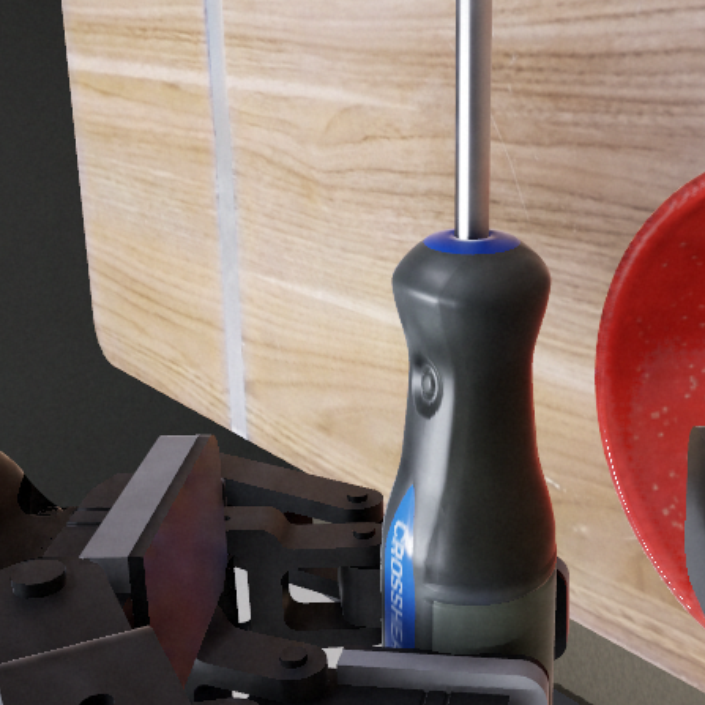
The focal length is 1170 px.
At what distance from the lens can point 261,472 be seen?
295mm

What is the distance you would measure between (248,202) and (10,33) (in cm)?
144.2

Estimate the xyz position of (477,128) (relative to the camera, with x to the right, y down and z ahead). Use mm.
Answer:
(21, -37, 193)

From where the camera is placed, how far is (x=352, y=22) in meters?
0.552

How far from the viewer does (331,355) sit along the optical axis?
630mm

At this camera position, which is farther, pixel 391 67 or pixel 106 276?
pixel 106 276

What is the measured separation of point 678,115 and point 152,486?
31.6cm

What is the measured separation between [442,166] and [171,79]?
0.260 meters

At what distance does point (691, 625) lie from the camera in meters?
0.452

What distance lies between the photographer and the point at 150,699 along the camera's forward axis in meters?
0.087

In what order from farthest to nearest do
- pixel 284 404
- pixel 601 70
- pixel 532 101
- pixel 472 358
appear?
pixel 284 404 → pixel 532 101 → pixel 601 70 → pixel 472 358

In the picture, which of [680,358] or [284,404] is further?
[284,404]

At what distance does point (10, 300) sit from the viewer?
2.048 meters

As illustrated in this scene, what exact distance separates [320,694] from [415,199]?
1.171 ft

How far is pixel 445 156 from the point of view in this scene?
0.516m

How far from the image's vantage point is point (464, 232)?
199mm

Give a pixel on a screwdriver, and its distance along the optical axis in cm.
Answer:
(483, 451), 20.4 cm

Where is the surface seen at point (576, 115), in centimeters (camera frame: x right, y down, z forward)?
(8.6, -9.2, 44.5)
